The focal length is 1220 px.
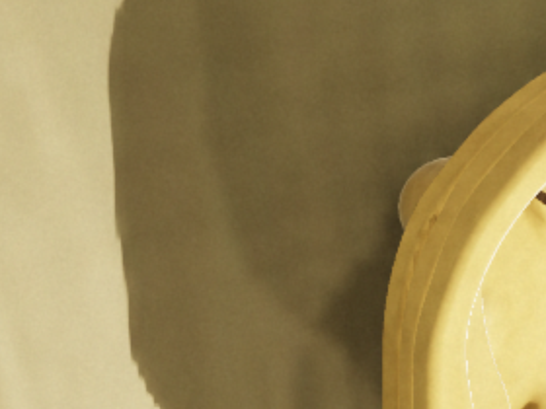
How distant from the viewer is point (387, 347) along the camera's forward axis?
0.551 feet

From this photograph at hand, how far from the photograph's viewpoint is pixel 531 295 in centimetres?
21.5

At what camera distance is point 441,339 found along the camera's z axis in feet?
0.51

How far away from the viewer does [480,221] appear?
0.15m

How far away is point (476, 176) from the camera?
0.520ft

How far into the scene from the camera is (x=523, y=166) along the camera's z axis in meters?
0.15

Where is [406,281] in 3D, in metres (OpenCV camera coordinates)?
(0.018, 0.010, 0.164)

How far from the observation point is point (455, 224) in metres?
0.16

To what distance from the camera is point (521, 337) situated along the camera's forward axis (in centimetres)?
21.7

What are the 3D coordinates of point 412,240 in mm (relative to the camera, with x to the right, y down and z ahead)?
(19, 5, 164)

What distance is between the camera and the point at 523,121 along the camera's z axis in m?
0.16
